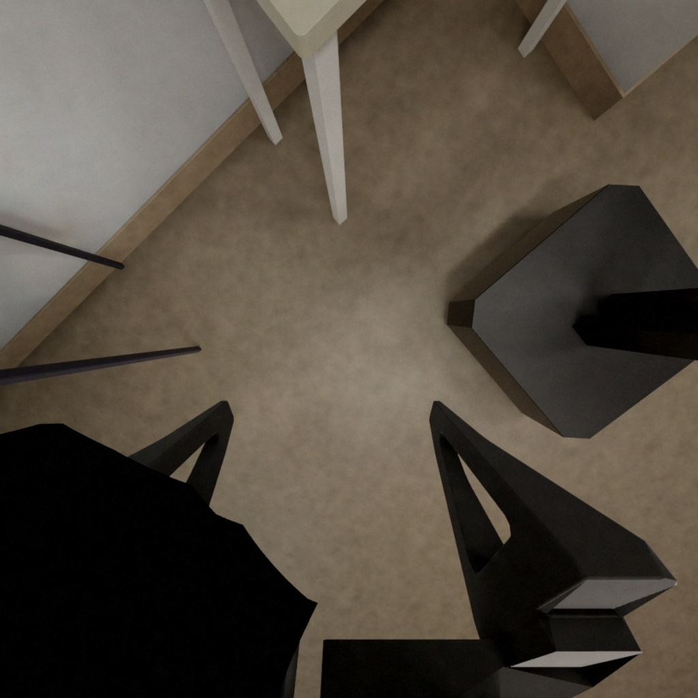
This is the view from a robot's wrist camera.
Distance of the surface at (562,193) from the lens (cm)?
96.4 centimeters
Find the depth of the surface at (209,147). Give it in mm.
879 millimeters
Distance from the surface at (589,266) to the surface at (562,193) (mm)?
410 millimeters
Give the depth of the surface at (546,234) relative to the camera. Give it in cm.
77.1 centimeters
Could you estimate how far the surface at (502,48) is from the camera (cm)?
90.1 centimeters
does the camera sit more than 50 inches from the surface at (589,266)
no
